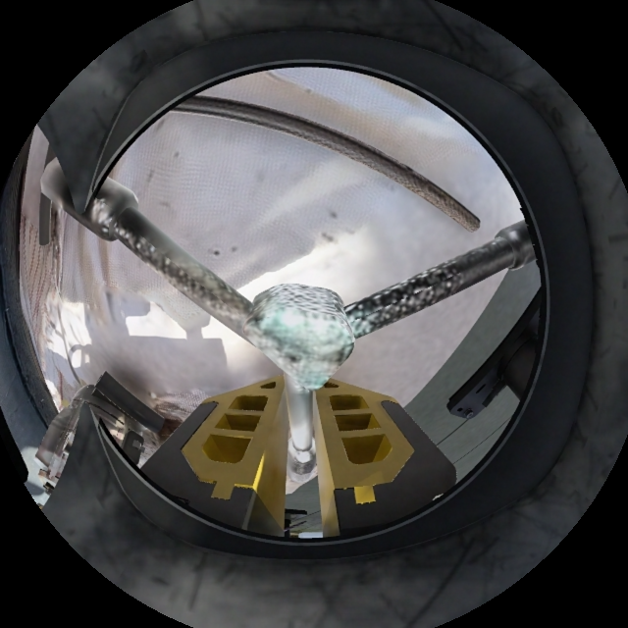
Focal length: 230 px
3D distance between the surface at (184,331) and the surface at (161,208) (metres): 0.082
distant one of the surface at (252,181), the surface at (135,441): surface at (135,441)
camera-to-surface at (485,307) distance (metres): 0.161
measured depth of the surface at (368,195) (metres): 0.111
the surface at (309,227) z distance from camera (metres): 0.120
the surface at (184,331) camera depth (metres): 0.142
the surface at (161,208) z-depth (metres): 0.102
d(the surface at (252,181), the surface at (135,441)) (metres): 0.237
